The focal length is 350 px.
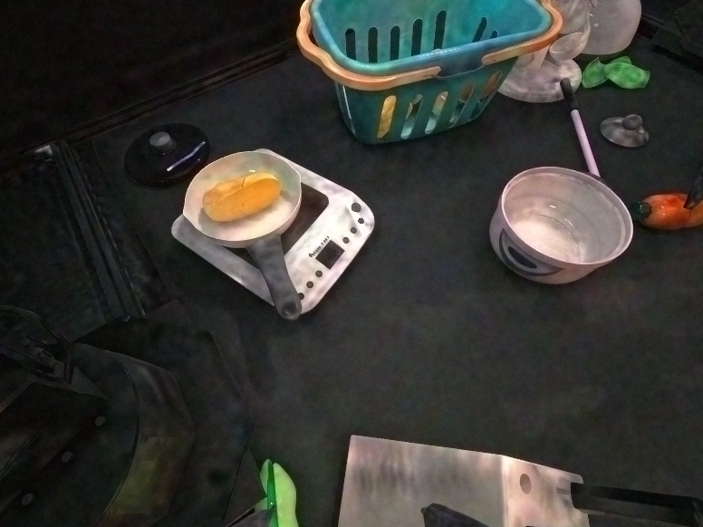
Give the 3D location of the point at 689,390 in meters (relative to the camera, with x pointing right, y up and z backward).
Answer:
(0.289, -0.109, -0.318)

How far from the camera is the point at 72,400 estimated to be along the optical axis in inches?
6.96

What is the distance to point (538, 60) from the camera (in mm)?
514

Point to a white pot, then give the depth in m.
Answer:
(580,215), 0.390 m

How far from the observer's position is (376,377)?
319 mm

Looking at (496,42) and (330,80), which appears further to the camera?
(330,80)

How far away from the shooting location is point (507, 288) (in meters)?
0.36

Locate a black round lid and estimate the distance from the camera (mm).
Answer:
(168, 158), 434 mm

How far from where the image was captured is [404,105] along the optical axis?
399mm

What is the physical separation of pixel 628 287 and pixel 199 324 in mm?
431

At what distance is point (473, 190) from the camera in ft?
1.40

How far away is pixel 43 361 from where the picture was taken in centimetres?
16.1

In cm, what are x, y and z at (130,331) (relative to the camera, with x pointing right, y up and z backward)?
(-19.6, -6.0, -29.6)

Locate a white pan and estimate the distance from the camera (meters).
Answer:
(255, 235), 0.351 meters

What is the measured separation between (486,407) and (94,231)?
1.448 feet

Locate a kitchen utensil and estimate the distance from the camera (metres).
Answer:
[571,7], 0.432 metres

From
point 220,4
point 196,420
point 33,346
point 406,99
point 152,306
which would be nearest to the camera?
point 33,346

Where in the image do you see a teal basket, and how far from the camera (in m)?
[361,3], 0.434 m

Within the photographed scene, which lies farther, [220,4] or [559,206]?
[220,4]

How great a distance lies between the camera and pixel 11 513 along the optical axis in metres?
0.17

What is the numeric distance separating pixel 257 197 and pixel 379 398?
224 millimetres

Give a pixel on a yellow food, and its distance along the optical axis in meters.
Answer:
[232,207], 0.340 meters

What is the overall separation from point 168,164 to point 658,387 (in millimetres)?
562
